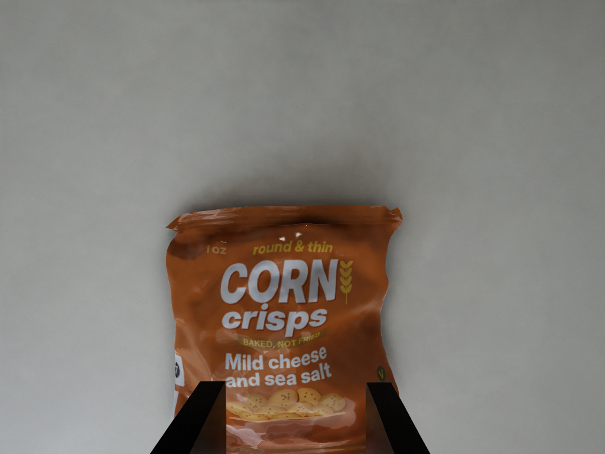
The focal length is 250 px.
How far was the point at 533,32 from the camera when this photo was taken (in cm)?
16.7

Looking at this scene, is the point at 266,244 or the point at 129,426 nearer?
the point at 266,244

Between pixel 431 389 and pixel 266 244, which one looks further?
pixel 431 389

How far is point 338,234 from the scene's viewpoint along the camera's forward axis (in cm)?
13.5

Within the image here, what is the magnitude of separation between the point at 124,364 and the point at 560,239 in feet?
1.007

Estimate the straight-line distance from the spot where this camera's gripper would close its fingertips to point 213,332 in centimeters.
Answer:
7.7

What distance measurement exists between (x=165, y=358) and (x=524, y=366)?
246mm

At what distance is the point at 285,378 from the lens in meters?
0.131

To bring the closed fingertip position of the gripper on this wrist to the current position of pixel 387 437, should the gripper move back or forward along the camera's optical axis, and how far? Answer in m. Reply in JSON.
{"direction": "back", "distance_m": 0.020}

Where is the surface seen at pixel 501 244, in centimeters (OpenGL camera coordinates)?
(13.7, -1.2, -17.1)

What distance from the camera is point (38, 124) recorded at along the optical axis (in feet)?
0.517

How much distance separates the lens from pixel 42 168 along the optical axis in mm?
159

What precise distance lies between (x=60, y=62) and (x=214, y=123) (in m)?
0.102

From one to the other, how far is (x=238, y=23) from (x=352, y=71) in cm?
7.9

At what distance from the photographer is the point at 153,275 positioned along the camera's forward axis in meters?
0.163

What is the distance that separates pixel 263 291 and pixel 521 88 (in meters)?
0.213

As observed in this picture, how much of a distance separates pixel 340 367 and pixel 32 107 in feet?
0.807

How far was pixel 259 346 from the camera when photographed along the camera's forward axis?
0.128 metres

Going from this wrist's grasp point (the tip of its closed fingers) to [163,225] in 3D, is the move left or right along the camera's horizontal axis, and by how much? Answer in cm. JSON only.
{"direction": "left", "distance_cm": 8.8}

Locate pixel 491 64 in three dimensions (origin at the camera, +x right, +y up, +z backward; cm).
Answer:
(12.6, 10.9, -16.6)

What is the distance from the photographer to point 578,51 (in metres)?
0.168

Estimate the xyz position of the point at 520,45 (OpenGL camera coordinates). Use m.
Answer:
(0.146, 0.121, -0.167)

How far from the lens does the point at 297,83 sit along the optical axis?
0.162 metres

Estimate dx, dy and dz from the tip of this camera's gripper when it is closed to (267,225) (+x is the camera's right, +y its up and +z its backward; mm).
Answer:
(-18, 53, -70)
